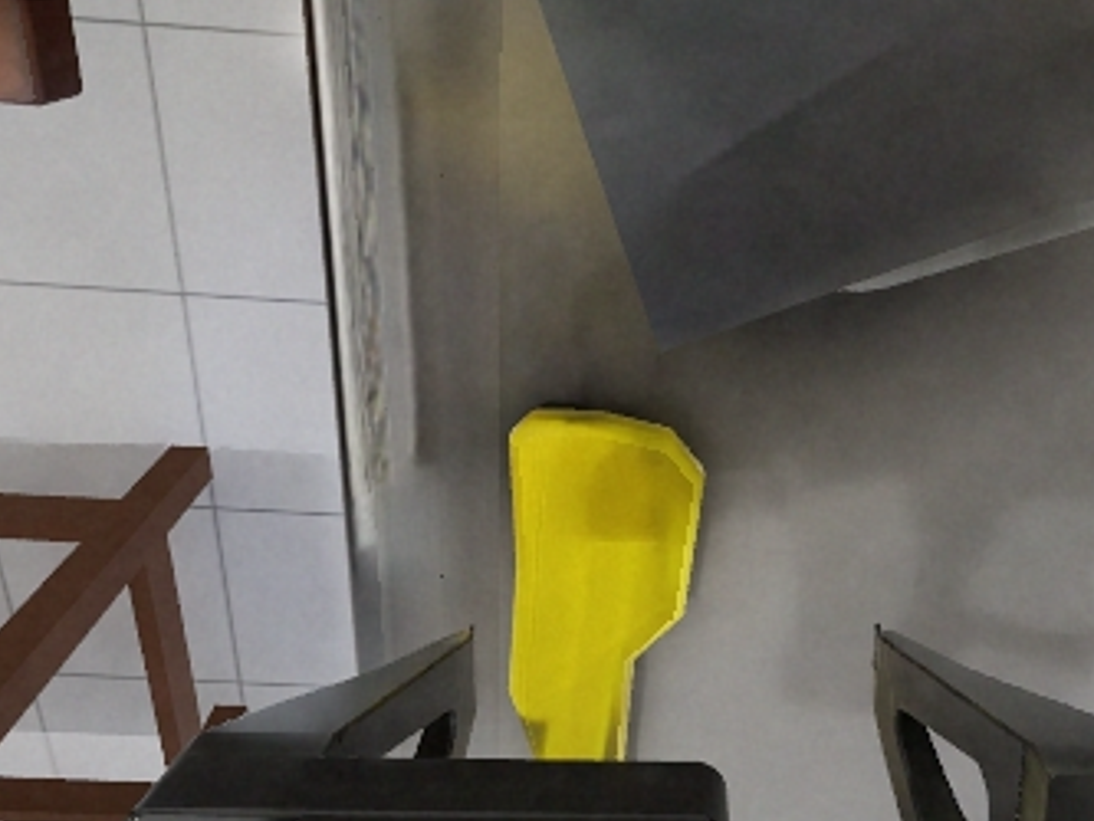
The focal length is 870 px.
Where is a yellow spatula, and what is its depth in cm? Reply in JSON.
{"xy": [586, 517], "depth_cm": 21.8}
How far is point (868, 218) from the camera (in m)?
0.137
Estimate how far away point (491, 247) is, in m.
0.201
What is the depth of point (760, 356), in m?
0.213
